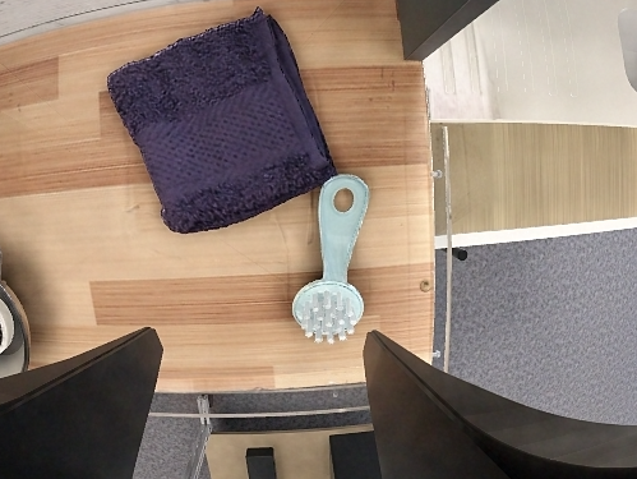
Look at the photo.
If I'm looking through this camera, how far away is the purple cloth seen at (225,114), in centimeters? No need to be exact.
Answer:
22 centimeters
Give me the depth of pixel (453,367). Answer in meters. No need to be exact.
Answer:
0.93 meters
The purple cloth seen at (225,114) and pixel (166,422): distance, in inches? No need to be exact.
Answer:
36 inches
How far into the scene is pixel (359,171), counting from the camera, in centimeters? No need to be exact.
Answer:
24 centimeters
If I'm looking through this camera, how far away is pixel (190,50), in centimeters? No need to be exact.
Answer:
22 centimeters
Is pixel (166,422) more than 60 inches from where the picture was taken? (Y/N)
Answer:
N
